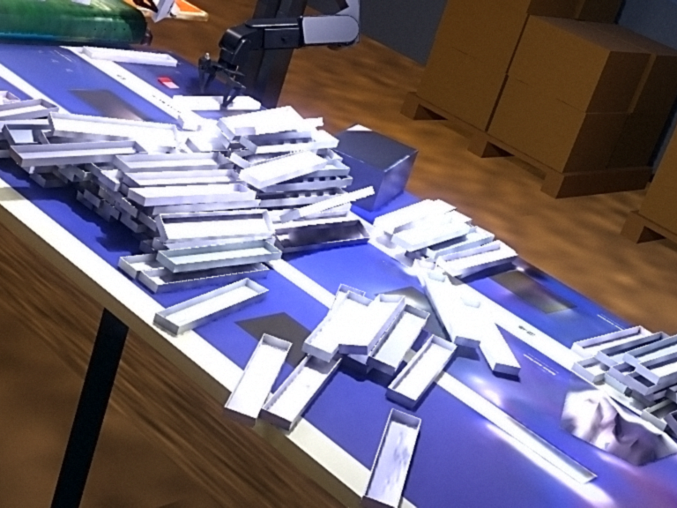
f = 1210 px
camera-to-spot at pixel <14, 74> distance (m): 3.15
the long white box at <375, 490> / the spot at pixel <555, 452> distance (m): 0.45
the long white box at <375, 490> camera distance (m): 1.88
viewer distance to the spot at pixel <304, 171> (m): 2.74
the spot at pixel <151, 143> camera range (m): 2.71
